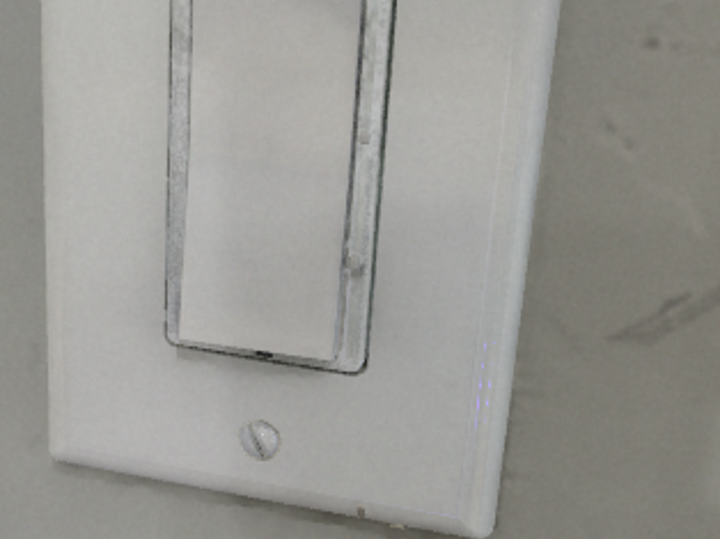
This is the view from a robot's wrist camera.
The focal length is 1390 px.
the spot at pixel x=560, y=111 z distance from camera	210 mm
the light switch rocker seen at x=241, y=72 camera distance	209 mm
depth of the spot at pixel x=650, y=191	211 mm
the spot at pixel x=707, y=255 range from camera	213 mm
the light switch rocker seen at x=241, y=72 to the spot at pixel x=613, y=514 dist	94 mm
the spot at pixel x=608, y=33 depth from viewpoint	205 mm
